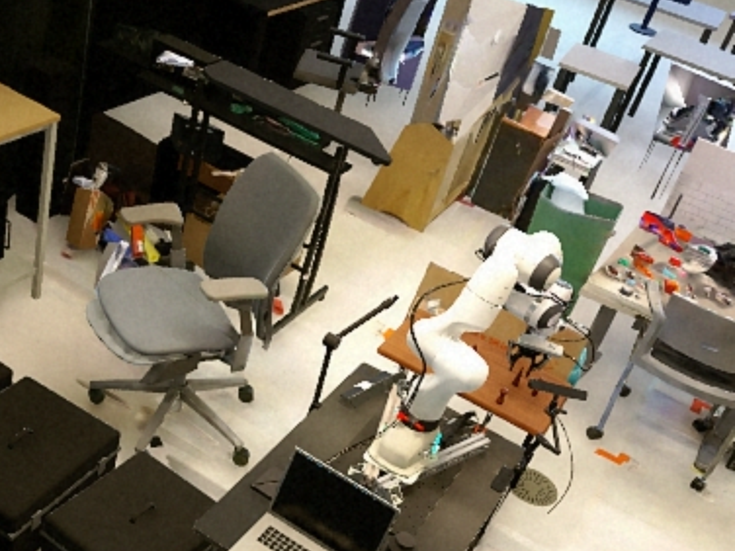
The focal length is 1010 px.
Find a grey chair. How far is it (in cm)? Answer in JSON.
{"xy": [155, 299], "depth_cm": 366.7}
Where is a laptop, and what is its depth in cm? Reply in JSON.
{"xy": [311, 546], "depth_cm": 260.0}
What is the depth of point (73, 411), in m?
3.530
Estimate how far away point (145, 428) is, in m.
3.774
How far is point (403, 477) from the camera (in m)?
2.820
